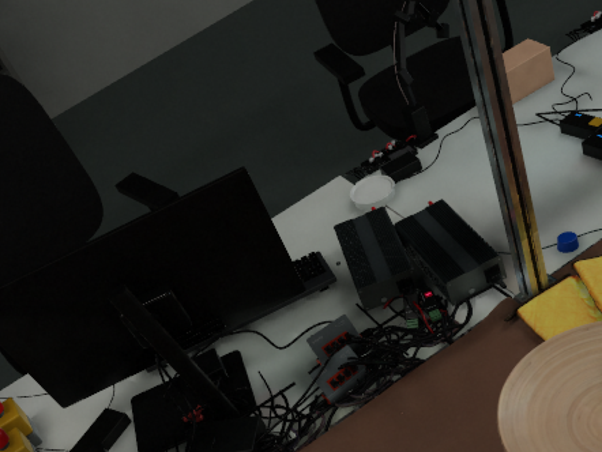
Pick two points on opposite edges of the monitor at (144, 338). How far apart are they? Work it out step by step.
True size ≈ 52.0 cm
Opposite edges: (43, 388), (293, 266)
Size in the image = √((293 − 43)² + (388 − 266)²) = 278 px
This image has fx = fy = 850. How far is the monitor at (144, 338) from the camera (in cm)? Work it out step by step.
Distance = focal length × true size ÷ size in the image = 850 × 52.0 ÷ 278 = 159.0 cm
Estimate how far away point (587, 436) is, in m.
1.08
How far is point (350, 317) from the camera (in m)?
1.72
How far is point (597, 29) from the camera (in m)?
2.18
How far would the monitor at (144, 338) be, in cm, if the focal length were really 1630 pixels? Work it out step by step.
Distance = focal length × true size ÷ size in the image = 1630 × 52.0 ÷ 278 = 304.9 cm
